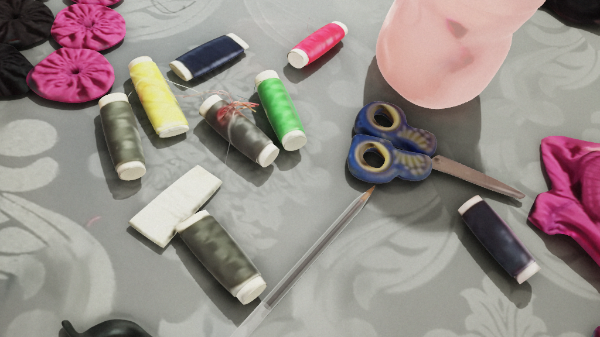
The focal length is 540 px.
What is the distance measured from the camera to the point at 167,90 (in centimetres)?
35.8

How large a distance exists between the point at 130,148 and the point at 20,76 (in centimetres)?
9.7

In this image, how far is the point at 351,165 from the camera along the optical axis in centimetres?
35.7

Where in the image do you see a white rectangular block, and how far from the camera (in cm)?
(188, 202), 32.3 cm

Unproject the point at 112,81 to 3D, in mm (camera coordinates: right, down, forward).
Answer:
(-126, -59, 364)

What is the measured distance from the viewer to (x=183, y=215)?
1.042ft

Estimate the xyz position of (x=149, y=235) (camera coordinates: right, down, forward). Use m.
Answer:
(-0.086, 0.038, 0.307)

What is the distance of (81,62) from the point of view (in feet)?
1.20

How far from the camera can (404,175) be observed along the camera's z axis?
361 mm

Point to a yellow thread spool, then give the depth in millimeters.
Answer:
[160,117], 347 millimeters

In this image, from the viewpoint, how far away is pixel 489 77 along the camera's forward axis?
0.39m

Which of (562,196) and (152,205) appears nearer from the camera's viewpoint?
(152,205)

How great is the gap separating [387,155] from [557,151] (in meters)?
0.14

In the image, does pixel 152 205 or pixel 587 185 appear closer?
pixel 152 205

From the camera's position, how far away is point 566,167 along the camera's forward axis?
0.39 m

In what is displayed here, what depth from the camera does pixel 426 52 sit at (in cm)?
36.4

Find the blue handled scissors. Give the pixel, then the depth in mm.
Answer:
(402, 163), 363 mm

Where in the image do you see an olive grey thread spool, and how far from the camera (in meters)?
(217, 244), 0.301 meters

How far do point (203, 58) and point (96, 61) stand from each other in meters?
0.07

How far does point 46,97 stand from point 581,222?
358 millimetres

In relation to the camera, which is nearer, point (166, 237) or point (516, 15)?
point (166, 237)
